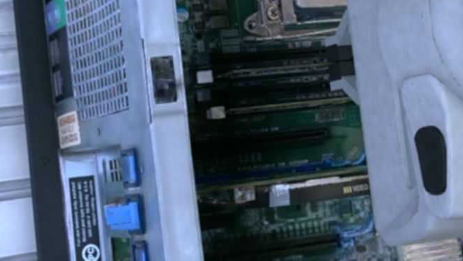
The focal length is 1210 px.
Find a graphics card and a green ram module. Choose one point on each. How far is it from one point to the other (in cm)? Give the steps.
Graphics card: pixel (323, 183), depth ≈ 63.0 cm
Green ram module: pixel (323, 102), depth ≈ 68.7 cm
Offset across the image ≈ 3.9 cm
Depth offset = 68.7 - 63.0 = 5.7 cm
Distance = √(offset across the image² + depth offset²) = √(3.9² + 5.7²) = 6.9 cm
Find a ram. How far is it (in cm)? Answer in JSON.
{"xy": [284, 69], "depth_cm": 67.2}
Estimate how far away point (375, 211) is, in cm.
62.3
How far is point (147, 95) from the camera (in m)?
0.513
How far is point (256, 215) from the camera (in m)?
0.688
